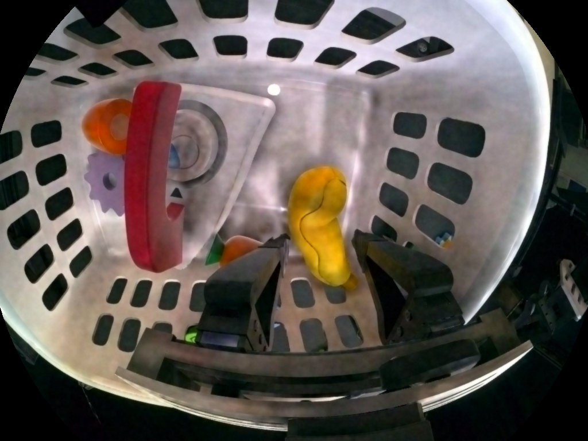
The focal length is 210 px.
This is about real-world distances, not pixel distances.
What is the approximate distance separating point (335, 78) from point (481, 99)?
0.087m

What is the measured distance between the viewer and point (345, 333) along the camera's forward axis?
0.269 m

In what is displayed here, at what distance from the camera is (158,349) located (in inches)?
2.19

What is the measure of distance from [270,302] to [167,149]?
8.9 centimetres

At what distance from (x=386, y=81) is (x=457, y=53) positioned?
0.058 meters

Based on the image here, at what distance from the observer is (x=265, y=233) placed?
15.9 centimetres

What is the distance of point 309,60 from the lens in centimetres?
8.7

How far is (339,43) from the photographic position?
0.213ft

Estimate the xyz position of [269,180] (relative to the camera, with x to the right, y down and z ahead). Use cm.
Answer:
(-1.7, -2.7, 13.9)

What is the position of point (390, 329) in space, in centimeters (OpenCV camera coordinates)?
(5.1, 5.8, 9.4)

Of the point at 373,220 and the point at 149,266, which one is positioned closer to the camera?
the point at 149,266

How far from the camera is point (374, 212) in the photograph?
0.146 meters

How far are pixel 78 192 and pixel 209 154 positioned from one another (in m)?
0.122

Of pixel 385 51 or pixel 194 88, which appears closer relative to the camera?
pixel 385 51

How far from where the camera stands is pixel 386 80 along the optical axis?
9.8cm

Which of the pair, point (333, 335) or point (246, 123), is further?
point (333, 335)

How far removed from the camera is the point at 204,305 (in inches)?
7.51
